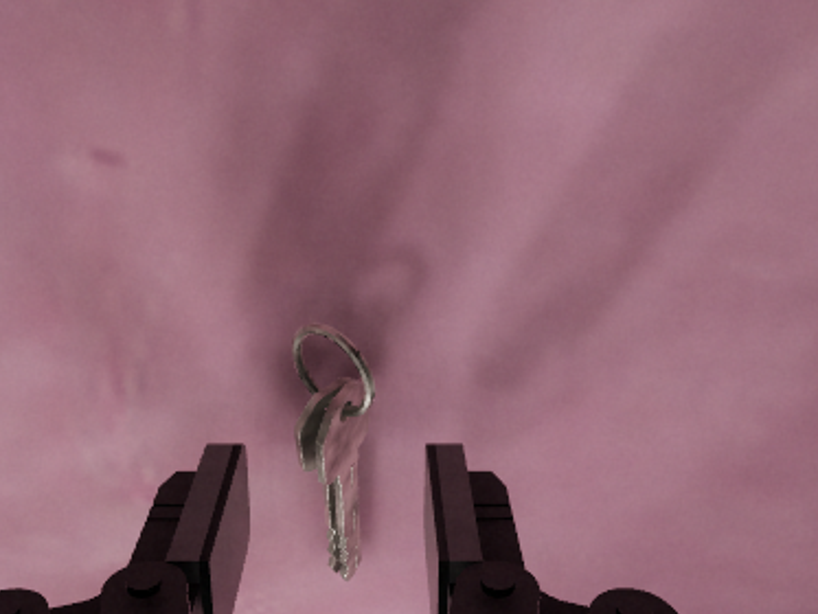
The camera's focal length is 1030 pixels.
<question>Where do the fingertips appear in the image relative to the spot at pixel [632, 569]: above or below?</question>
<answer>In the image, the fingertips are above the spot at pixel [632, 569].</answer>
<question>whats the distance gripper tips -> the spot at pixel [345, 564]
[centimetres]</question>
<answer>The distance separating the spot at pixel [345, 564] from the fingertips is 3.3 centimeters.</answer>
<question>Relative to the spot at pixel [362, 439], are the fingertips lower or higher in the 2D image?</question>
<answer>In the 2D image, the fingertips appear lower than the spot at pixel [362, 439].</answer>
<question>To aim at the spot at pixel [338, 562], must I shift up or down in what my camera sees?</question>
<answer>Seen from the hand camera, aiming at the spot at pixel [338, 562] calls for a shift down.</answer>
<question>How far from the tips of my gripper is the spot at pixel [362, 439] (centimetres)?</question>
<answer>Straight-line range from the fingertips to the spot at pixel [362, 439]: 1.6 centimeters.</answer>
